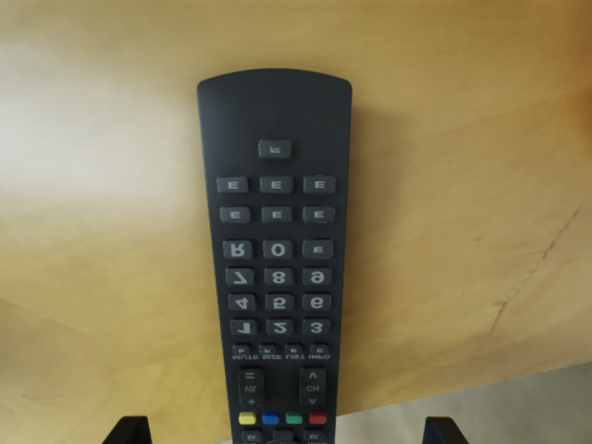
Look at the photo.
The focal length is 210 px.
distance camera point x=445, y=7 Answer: Somewhere near 79mm.
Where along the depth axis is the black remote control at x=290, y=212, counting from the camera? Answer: Its depth is about 69mm.
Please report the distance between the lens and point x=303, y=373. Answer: Estimated at 85mm.
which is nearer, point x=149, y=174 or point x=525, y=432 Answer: Looks like point x=149, y=174.
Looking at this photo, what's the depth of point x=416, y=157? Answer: It's 91mm away.
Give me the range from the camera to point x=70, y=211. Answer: 96mm, roughly.
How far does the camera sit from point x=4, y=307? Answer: About 107mm from the camera.
